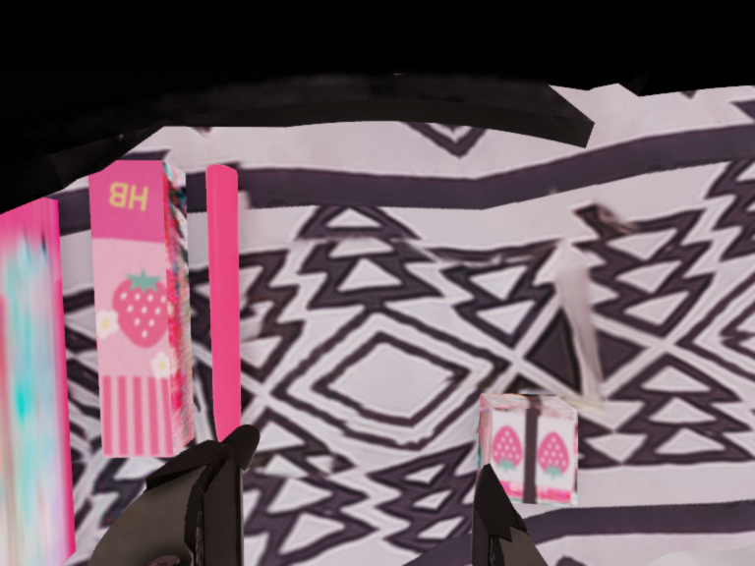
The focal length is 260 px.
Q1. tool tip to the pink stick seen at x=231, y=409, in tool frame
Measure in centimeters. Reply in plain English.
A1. The hand-frame displacement from the fingertips to the pink stick seen at x=231, y=409 is 8.2 centimetres to the left, 0.3 centimetres up and 4.7 centimetres forward.

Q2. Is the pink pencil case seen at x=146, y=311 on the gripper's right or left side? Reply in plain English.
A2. Horizontally, the pink pencil case is offset from the gripper to the left.

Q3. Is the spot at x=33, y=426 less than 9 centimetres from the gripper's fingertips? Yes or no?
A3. No.

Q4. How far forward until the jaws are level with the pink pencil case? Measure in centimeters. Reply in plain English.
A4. The approach-axis offset between the TCP and the pink pencil case is 4.2 centimetres.

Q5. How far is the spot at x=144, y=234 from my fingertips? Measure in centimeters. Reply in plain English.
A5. The spot at x=144, y=234 is located 17.0 centimetres from the end effector's fingertips.

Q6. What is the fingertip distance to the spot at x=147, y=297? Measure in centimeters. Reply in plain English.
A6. From the end effector fingertips to the spot at x=147, y=297 it is 15.0 centimetres.

